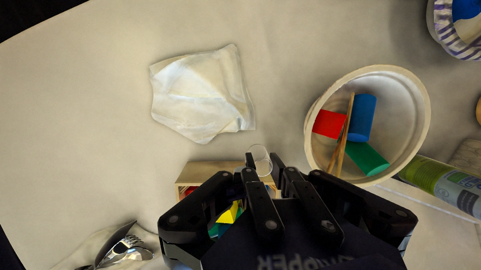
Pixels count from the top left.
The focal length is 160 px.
Is the wooden chopstick seen at (338, 165) found on the right side of the jaws from the camera's view? Reply YES or NO.
Answer: YES
The red block seen at (323, 122), left or right of the fingertips, and how much?
Answer: right by 7.7 cm
how far sideways is the green block seen at (363, 150) from the tool tip
Answer: right by 14.3 cm
How would you describe where the cutlery seen at (121, 248) is, relative to the fingers, on all three gripper axes?
Answer: left by 22.8 cm, down by 19.8 cm, forward by 6.4 cm
which way to nudge the arm for the white napkin seen at (199, 105), left or right
Answer: left
How far must you still advance to be level with the green block seen at (363, 150)?
Answer: 3.1 cm
